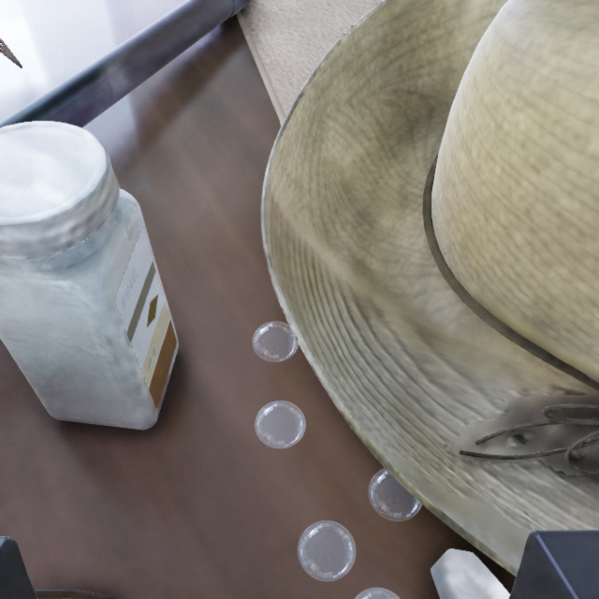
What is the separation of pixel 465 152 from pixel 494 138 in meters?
0.019

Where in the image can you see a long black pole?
[124,61]

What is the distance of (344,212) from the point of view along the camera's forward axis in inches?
11.14

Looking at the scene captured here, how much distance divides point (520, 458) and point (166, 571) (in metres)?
0.122

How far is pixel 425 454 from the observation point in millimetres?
207

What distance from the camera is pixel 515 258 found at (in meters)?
0.189

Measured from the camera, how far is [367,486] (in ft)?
0.719

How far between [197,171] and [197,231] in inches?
1.80

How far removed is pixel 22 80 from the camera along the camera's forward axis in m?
0.381

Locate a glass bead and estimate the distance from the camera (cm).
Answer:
[323, 537], 19.8 cm

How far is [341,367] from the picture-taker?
227 mm

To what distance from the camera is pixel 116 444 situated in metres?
0.228

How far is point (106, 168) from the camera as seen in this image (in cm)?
16.2

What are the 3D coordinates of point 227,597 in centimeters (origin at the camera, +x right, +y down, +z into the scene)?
(-2.3, 9.5, 19.5)

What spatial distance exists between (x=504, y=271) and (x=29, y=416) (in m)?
0.182

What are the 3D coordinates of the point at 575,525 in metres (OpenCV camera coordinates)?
(0.087, 0.071, 0.192)

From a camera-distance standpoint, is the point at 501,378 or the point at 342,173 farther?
the point at 342,173

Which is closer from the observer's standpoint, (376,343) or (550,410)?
(550,410)

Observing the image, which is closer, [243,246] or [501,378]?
[501,378]
